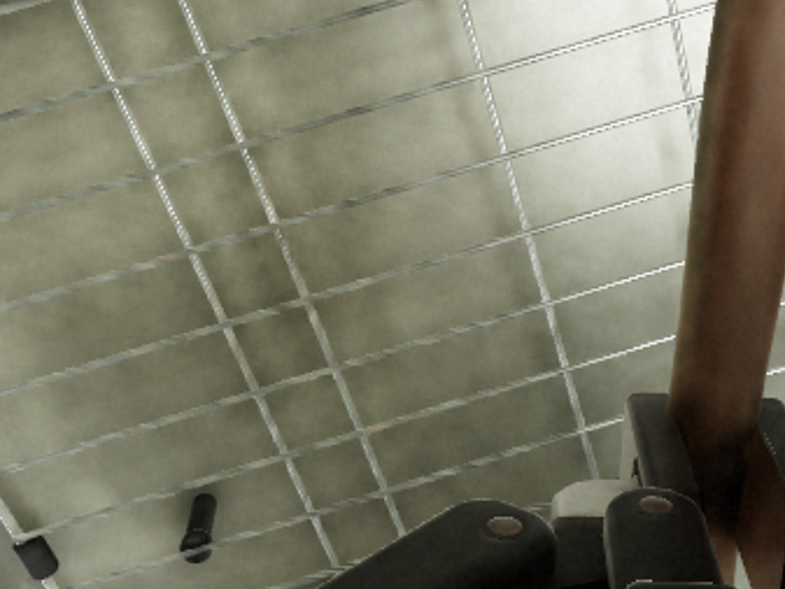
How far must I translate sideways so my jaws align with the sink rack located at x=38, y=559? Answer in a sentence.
My estimate is 19.8 cm to the left.
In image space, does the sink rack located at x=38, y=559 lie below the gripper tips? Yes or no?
Yes.
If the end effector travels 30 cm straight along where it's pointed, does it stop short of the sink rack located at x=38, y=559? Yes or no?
No.
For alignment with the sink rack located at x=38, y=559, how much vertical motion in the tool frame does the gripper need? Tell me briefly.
Approximately 12.0 cm down.
